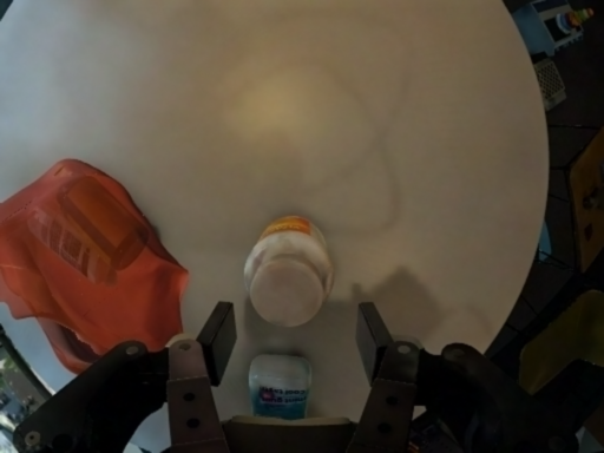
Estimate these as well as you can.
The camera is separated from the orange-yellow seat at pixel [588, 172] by 54.0cm.
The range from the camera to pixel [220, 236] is 23.2cm.
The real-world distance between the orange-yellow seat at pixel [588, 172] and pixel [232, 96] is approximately 104.1cm.
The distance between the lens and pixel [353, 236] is 23.2cm.
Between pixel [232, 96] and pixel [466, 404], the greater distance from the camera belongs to pixel [232, 96].
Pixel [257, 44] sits 19.9cm from the camera.
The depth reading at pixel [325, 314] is 24.7cm.
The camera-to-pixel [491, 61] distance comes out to 19.7cm.
